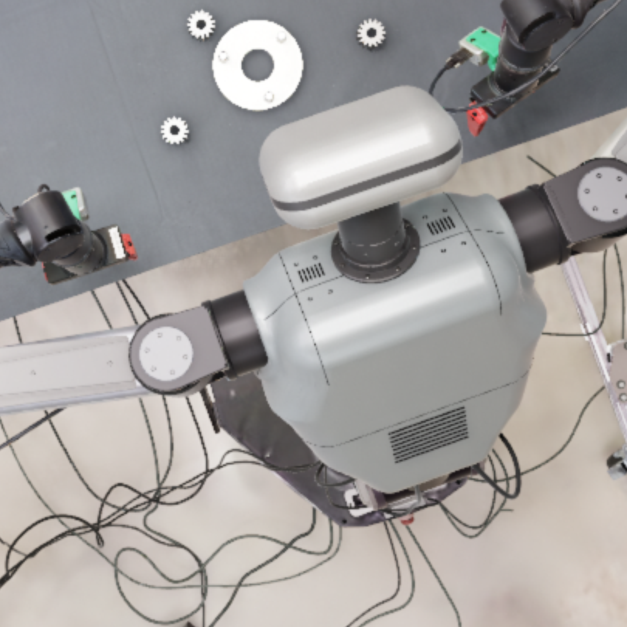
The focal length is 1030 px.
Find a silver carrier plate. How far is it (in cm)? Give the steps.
Pixel: (276, 42)
Edges: (257, 20), (257, 109)
Apparent size = 109 - 20 = 89 px
Physical size ≈ 13.7 cm
Distance = focal length × physical size / apparent size = 1030 × 13.7 / 89 = 158.6 cm
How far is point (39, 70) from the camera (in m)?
1.594
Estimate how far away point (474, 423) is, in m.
1.219
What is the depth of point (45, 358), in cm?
112.2
